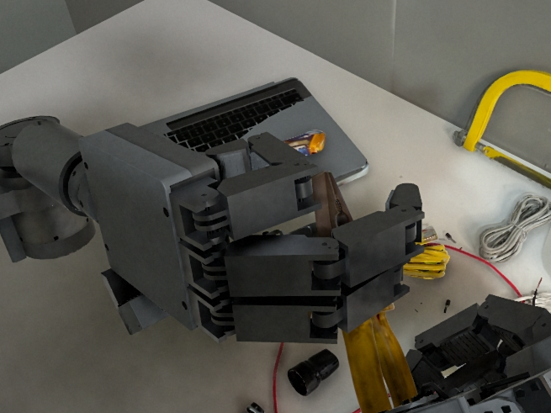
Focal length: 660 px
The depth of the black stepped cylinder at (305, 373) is 0.601 meters.
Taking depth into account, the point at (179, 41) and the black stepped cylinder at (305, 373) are 0.636 meters apart.
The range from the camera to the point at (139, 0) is 1.327 meters.
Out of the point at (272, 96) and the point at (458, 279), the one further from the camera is the point at (272, 96).
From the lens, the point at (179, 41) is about 1.050 meters away.
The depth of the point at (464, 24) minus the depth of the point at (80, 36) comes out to -0.319 meters.
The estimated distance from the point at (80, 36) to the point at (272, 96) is 0.384 meters.
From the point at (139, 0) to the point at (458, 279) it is 0.926 meters.
